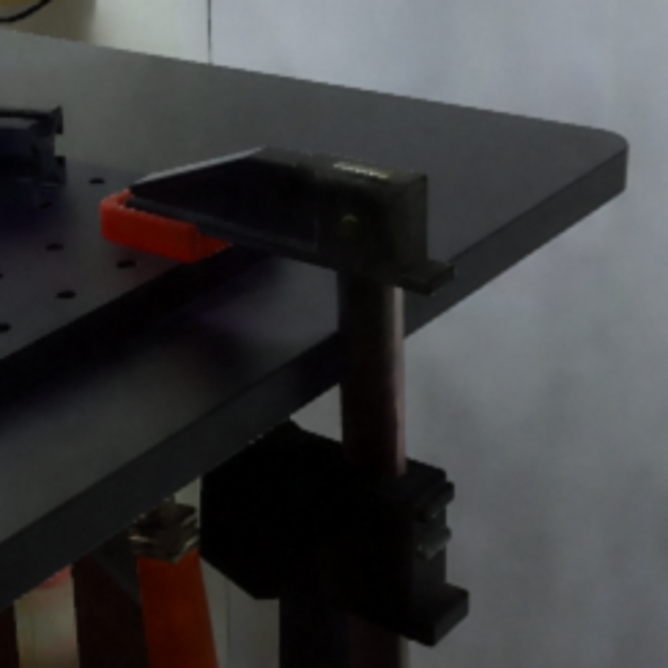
Guess how far the point at (532,102) is from the lens. Measure in centimetres. Just the number.
108

From the camera's point of view, is the point at (494,584) or the point at (387,425) farther away?
point at (494,584)

What distance is the point at (573,231) from the camera at in centimetres? Just the number.
108

I'd like to know the distance between the point at (494,584) and the point at (280,502). Measure in centimetres. Just the number.
75

